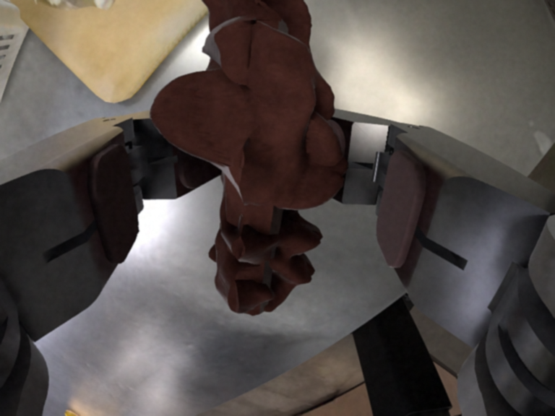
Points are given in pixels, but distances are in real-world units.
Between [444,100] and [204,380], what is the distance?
47.2cm

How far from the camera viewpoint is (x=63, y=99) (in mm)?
200

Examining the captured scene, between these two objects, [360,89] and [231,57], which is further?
[360,89]

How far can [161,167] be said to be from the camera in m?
0.10

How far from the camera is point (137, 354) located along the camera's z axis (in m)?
0.35

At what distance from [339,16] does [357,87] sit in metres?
0.06

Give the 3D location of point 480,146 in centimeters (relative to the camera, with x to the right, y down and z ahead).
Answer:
(19.7, -6.0, 22.6)

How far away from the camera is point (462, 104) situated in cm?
20.9

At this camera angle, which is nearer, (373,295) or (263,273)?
(263,273)

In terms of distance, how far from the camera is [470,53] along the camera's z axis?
0.617 ft

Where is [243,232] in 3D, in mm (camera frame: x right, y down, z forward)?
(-13, 10, 109)

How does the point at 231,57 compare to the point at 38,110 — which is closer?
the point at 231,57

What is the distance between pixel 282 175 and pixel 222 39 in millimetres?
50

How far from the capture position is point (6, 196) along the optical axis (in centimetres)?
3.6

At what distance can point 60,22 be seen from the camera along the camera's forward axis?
15.1 centimetres

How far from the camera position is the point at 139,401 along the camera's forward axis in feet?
1.41

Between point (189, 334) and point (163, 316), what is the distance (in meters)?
0.04

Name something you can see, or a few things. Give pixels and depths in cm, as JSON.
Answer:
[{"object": "brown cloth", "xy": [272, 77], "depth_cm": 7.6}]
